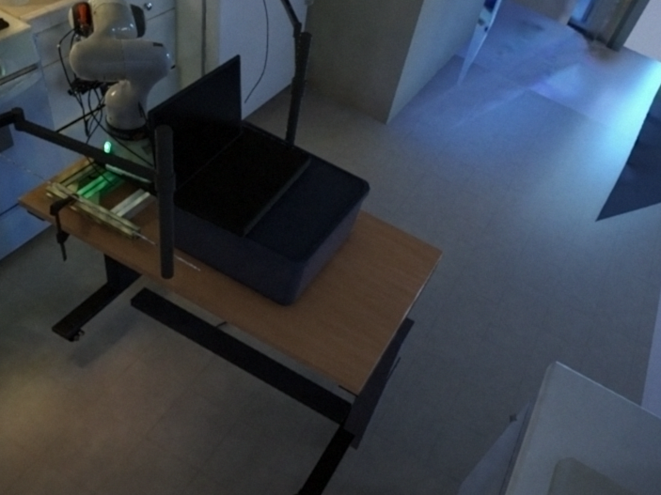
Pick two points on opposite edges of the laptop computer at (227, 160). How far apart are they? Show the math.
Physical size ≈ 37.2 cm
Edge pixels: (179, 91), (264, 214)
Apparent size = √((264 - 179)² + (214 - 91)²) = 150 px
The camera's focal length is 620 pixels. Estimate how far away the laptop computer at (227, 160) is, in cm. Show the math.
Depth = focal length · physical size / apparent size = 620 · 37.2 / 150 = 153.8 cm
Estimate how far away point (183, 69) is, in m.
2.990
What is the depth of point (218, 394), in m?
2.320
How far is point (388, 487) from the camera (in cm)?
223.7
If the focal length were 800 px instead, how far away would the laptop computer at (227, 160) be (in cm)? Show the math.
Depth = focal length · physical size / apparent size = 800 · 37.2 / 150 = 198.4 cm
